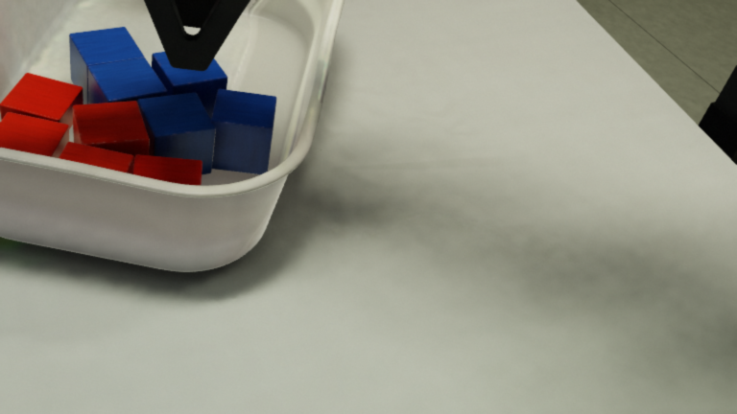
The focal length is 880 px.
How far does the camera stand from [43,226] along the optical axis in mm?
393

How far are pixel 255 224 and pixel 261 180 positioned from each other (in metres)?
0.04

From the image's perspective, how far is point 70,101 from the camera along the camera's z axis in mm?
458

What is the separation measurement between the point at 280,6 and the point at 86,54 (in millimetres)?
152

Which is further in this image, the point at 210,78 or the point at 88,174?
the point at 210,78

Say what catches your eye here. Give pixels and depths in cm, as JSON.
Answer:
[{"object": "blue block", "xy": [102, 42], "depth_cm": 47.4}]

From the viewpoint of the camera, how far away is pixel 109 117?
0.43m

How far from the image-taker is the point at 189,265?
0.41 meters

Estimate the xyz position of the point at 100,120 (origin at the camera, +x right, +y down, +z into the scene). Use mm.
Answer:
(-131, -42, 428)

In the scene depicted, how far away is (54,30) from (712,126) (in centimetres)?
67.3

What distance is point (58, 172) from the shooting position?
364mm

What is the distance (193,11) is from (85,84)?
0.11 metres

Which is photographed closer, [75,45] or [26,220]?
[26,220]

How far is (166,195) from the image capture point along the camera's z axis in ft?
1.20

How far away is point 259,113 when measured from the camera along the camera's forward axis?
0.45 metres

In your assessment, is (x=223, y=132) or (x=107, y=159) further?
(x=223, y=132)

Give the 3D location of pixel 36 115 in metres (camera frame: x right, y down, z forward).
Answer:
(-0.169, -0.047, 0.445)

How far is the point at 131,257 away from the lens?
0.40m
